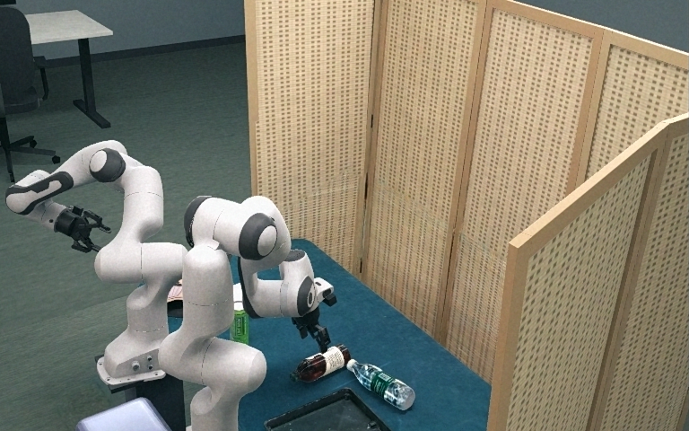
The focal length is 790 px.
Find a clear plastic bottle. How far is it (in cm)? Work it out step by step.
Location: (381, 382)
Opposite edges: (351, 366), (412, 403)
Span in the image = √((412 − 351)² + (403 − 366)²) = 71 px
Physical span ≈ 21.2 cm
Depth = focal length × physical span / span in the image = 790 × 21.2 / 71 = 235.9 cm
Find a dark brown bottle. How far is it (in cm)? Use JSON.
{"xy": [306, 367], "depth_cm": 225.5}
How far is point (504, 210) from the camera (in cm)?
257.8
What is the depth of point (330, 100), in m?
2.898
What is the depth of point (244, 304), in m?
2.029
